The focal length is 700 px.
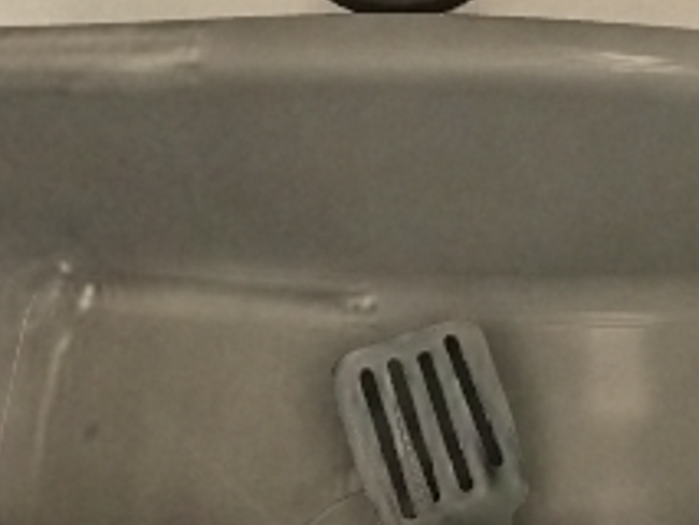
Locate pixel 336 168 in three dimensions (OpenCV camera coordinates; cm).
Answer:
(-0.2, -1.6, 12.1)

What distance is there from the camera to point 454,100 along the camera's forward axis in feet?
0.34

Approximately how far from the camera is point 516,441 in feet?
0.45

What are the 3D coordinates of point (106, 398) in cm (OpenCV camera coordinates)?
(-5.5, 3.3, 15.4)

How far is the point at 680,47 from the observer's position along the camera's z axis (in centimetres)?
9.5

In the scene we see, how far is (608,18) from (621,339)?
74 mm

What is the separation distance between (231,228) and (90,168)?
31mm

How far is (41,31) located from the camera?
0.11 meters

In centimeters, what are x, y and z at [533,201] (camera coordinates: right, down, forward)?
(3.3, -1.1, 12.4)

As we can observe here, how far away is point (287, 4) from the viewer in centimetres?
11.3

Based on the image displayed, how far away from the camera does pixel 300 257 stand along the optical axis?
0.15 m

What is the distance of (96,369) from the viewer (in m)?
0.16

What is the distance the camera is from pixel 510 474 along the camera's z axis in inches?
5.31

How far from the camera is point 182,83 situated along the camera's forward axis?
0.344 ft

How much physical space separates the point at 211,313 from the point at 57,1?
76mm
